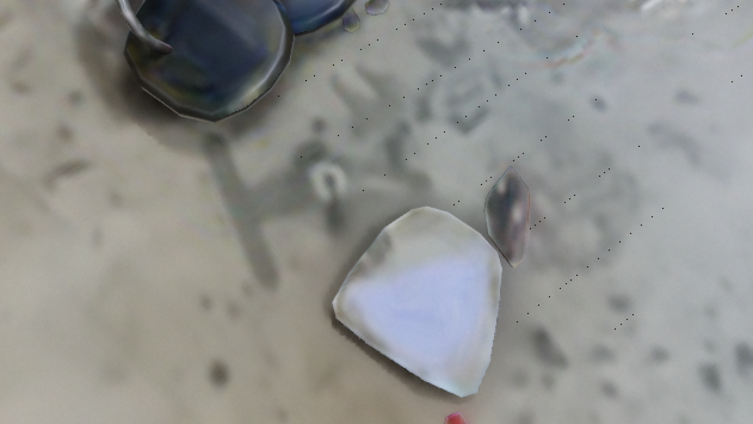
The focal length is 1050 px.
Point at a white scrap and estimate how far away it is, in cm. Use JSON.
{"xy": [436, 312], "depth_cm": 15.5}
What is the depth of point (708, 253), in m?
0.163
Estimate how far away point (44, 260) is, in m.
0.152
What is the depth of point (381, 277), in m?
0.155
